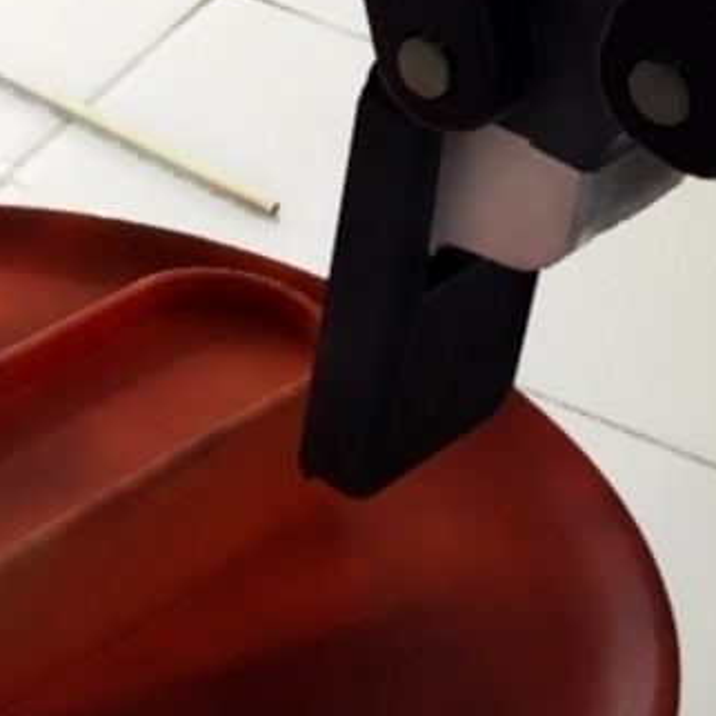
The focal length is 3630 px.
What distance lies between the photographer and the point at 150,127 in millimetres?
867

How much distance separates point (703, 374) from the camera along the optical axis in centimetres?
81.9

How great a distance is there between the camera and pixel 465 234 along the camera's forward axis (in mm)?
272

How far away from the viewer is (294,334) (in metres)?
0.344

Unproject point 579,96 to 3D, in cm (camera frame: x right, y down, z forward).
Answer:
(1.6, -1.9, 26.1)

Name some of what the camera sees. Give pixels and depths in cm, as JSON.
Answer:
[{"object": "wooden stick", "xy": [272, 205], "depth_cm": 84.1}]

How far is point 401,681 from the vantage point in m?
0.323

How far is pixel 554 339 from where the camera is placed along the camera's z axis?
82.1 cm

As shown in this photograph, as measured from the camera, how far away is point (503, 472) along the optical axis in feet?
1.156

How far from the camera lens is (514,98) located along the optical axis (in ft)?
0.854

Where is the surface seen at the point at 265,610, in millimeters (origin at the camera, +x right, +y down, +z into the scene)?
(-8, 23, 328)

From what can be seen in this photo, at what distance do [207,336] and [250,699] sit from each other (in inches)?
1.59
